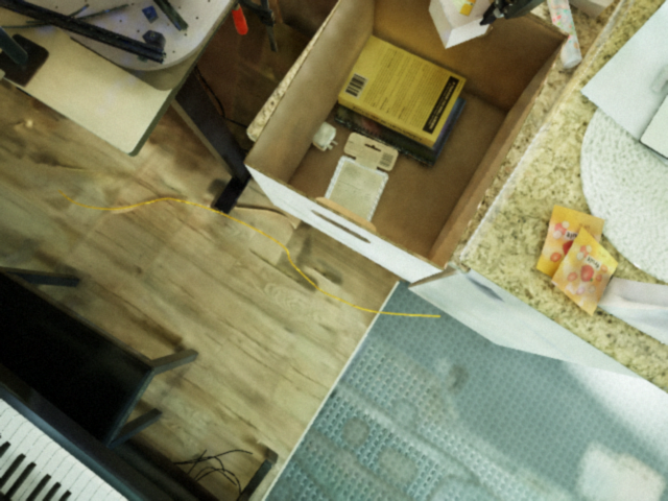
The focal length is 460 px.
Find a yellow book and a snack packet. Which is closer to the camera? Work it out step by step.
Yellow book: pixel (381, 67), depth ≈ 87.8 cm
Snack packet: pixel (588, 257), depth ≈ 72.5 cm
Compare the depths: 72.5 < 87.8
Closer to the camera: snack packet
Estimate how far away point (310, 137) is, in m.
0.881
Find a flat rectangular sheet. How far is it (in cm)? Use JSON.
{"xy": [621, 86], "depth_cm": 78.4}
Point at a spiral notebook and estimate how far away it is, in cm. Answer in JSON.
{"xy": [391, 136], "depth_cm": 89.3}
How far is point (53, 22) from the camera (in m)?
0.848
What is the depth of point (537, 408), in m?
1.654
